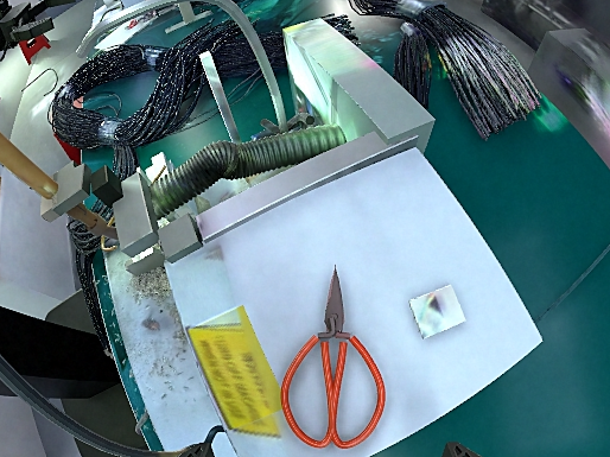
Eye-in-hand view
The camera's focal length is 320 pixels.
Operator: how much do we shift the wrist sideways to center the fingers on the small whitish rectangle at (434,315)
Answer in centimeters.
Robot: 7.3 centimeters right
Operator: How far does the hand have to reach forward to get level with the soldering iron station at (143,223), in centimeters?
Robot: 12.6 centimeters
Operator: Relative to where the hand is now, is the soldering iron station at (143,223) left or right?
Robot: left
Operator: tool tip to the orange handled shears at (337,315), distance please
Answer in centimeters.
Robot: 9.4 centimeters
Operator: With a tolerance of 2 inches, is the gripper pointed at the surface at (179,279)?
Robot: nope
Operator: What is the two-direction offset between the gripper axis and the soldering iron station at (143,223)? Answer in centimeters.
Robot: 14.5 centimeters left / 7.4 centimeters up
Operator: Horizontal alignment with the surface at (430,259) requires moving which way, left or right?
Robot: right
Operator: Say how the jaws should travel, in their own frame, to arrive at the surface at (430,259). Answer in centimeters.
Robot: 7.5 centimeters right / 4.7 centimeters up / 12.0 centimeters forward
